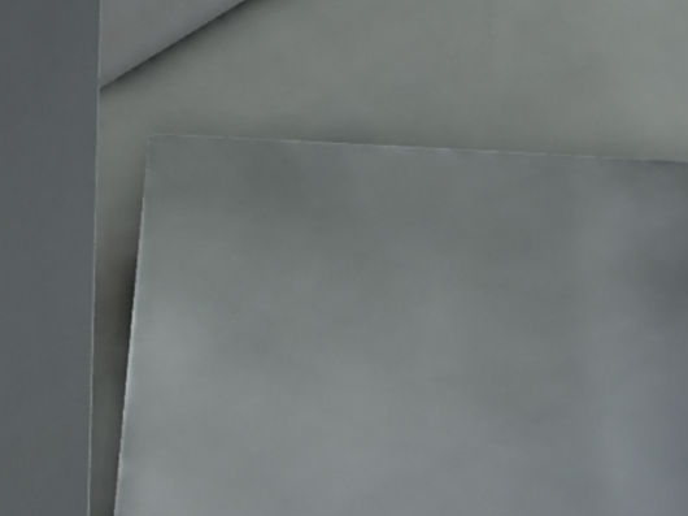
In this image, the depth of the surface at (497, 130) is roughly 74.2 cm.
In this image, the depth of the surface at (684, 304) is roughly 69.7 cm.
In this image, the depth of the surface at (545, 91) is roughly 74.8 cm.
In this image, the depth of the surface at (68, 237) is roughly 62.2 cm.
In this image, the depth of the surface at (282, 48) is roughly 75.1 cm.
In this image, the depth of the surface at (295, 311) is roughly 69.3 cm.
